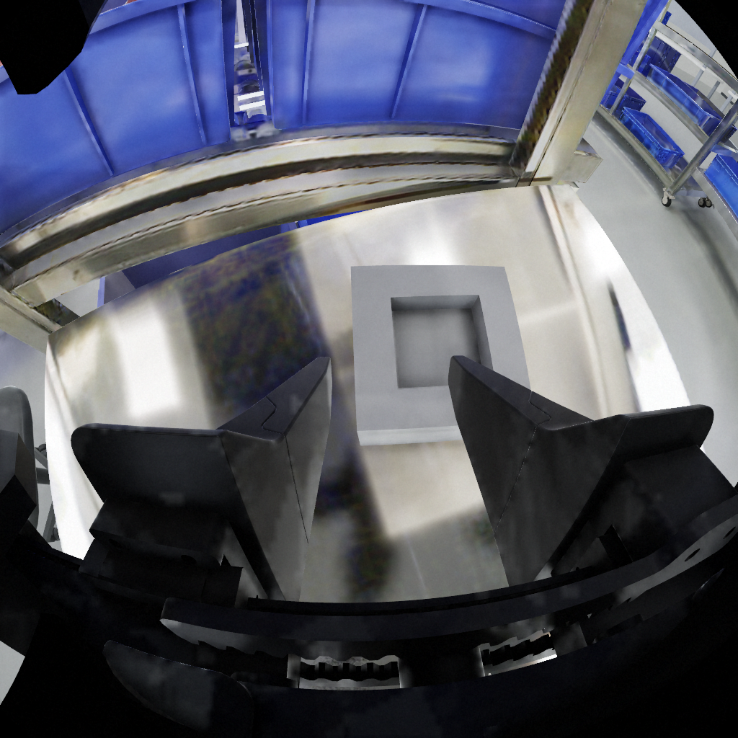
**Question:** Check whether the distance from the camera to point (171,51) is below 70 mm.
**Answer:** No.

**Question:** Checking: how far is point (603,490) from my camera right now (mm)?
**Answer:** The camera is 46 mm from point (603,490).

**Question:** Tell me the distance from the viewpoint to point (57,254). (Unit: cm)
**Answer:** About 23.5 cm.

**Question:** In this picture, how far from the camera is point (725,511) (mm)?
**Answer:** The depth is 27 mm.

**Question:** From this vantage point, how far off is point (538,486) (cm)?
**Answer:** Close to 6.2 cm.

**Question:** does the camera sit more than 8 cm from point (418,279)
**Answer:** Yes.

